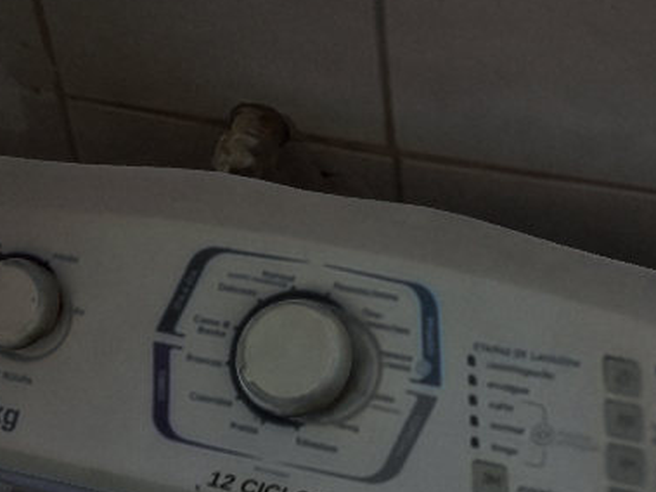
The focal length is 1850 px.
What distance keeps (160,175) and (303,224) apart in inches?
3.31

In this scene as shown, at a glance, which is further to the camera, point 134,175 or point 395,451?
point 134,175

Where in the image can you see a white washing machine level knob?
(14,316)

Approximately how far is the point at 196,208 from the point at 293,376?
0.111 metres

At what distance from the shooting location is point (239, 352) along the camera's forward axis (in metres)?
0.923

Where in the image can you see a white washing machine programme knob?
(286,364)

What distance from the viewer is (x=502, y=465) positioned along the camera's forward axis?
2.941 feet

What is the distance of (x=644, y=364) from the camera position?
89.3cm

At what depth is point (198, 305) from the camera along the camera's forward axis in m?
0.951

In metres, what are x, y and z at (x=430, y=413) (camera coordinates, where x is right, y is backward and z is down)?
(0.050, -0.912, 0.082)

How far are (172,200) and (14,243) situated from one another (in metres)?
0.090

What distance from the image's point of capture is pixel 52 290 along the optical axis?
96.3 centimetres

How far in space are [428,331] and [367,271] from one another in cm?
4.5

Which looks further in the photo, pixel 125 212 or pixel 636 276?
pixel 125 212

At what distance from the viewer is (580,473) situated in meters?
0.886

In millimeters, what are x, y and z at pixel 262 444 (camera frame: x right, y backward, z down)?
(-33, -926, 99)

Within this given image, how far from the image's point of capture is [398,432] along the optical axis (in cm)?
91.3

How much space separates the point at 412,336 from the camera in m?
0.923
